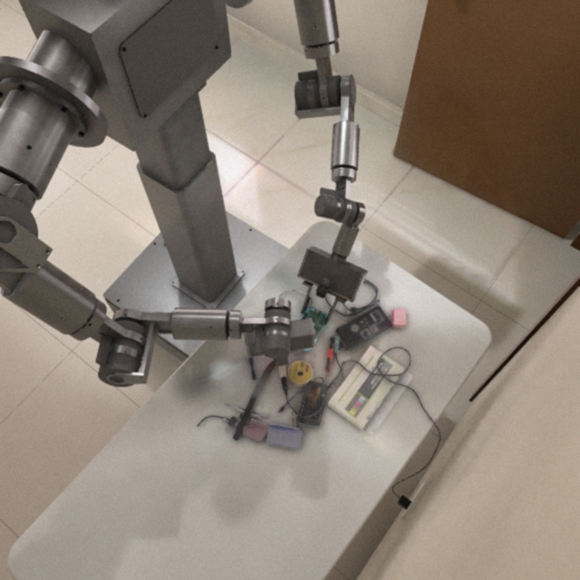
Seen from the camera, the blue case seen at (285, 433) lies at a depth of 5 ft.
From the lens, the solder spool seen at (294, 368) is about 5 ft away.
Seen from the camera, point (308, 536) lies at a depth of 5 ft.
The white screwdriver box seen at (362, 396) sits 5 ft from the camera.
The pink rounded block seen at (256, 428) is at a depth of 5 ft.
